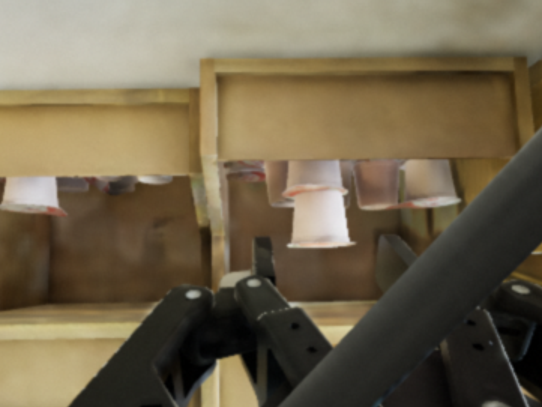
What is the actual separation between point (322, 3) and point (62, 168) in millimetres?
159

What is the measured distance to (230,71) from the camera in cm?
19.9

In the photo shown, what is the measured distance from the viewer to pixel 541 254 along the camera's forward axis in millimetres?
224

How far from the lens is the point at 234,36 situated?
186 mm

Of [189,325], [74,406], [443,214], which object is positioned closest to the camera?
[74,406]

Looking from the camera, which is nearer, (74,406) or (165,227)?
(74,406)

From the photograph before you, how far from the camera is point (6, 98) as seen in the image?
0.221 metres

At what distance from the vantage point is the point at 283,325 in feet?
0.304

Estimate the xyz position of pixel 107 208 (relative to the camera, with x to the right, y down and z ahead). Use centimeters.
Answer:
(-15.2, 0.5, 36.2)

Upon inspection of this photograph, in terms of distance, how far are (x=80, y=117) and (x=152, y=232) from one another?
15.5 cm

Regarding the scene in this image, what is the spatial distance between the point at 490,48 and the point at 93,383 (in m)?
0.222

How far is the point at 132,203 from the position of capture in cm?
36.4

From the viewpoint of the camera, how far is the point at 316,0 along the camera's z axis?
16.5cm

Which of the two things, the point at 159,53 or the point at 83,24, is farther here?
the point at 159,53

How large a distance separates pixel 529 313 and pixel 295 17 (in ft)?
0.459

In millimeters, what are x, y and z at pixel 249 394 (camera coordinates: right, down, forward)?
(-10, 87, 174)

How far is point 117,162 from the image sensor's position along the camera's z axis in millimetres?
222
